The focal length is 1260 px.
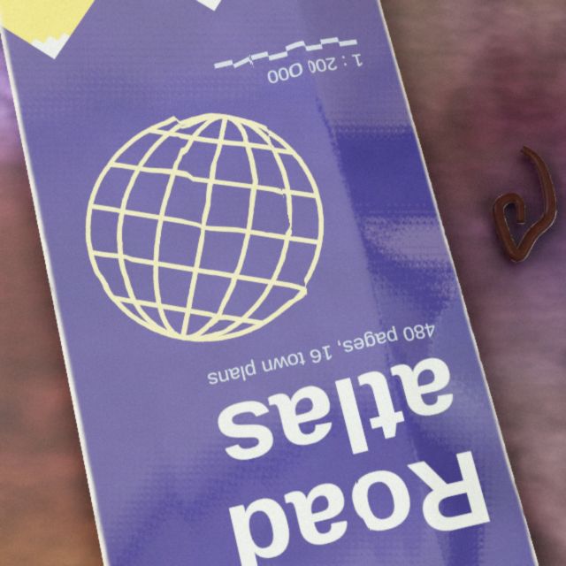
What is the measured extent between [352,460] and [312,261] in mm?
53

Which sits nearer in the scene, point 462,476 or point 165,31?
point 462,476

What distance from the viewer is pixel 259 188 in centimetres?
33.5

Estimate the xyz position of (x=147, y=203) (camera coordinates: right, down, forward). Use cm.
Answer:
(-3.6, -2.1, 33.4)

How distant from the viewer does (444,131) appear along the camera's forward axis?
372 mm

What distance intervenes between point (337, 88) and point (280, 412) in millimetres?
90

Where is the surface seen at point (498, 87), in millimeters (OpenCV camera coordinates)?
(64, -58, 375)

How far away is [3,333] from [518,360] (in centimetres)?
14.5

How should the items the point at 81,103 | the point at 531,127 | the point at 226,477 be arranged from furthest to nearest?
the point at 531,127 → the point at 81,103 → the point at 226,477

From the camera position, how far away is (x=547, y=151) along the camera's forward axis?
0.370m

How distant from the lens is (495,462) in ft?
1.046

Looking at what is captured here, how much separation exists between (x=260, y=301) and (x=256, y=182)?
0.106ft

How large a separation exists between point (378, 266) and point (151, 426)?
0.235ft

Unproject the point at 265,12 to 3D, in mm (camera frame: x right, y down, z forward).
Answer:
(-5, -74, 347)

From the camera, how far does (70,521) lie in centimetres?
34.1

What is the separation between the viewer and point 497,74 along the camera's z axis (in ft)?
1.235

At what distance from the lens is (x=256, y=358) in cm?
32.3

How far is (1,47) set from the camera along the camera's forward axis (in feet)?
1.236

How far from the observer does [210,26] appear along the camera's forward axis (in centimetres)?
34.7

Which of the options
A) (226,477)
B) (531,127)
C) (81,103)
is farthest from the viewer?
(531,127)

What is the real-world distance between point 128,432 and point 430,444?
0.250 ft

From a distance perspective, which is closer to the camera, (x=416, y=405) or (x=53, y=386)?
(x=416, y=405)

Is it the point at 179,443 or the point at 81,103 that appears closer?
the point at 179,443
